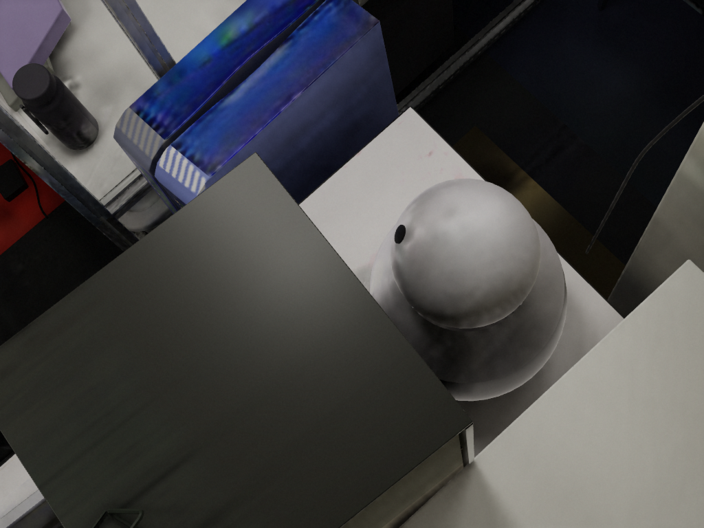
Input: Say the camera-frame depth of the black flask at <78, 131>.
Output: It's about 1.97 m away.
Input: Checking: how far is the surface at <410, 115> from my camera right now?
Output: I'd say 1.83 m.
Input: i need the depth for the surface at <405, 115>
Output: It's roughly 1.83 m from the lens.
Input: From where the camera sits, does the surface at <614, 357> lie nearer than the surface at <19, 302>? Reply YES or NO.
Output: YES
